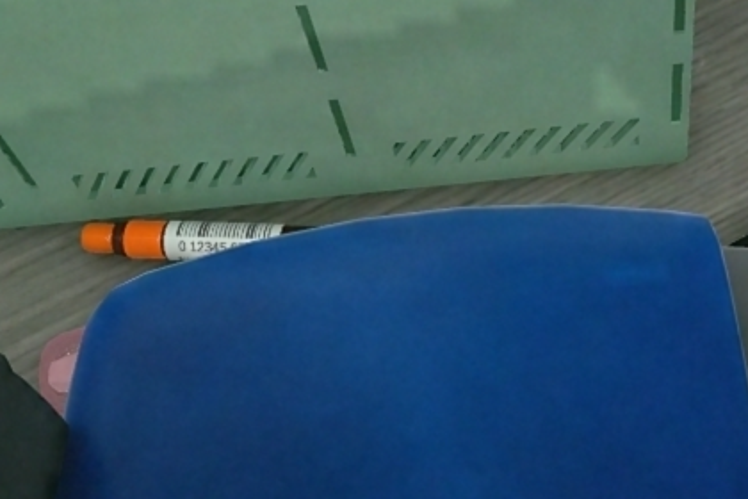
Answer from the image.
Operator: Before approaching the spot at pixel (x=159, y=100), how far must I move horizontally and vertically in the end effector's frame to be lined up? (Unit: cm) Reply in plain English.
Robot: Aligning the claw with the spot at pixel (x=159, y=100) in the end effector's frame takes 6.7 cm to the left and 1.9 cm down.
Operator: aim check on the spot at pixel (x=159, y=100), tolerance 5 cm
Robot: Nope.
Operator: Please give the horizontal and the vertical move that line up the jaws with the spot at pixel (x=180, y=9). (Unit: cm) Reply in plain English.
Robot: To line the gripper up with the spot at pixel (x=180, y=9), it should move 5.7 cm to the left and 0.5 cm up.
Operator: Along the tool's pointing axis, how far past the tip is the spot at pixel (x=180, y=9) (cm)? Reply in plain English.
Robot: The approach-axis offset between the TCP and the spot at pixel (x=180, y=9) is 19.7 cm.
